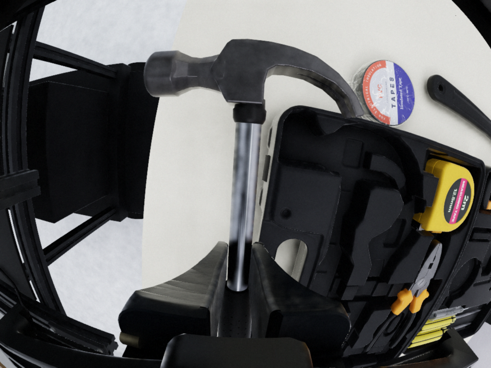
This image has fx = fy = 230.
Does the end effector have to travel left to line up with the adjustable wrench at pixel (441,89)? No
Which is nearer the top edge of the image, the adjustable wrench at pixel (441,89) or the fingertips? The adjustable wrench at pixel (441,89)
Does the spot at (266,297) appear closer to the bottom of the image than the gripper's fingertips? Yes
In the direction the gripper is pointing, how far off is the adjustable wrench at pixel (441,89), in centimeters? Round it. 5 cm
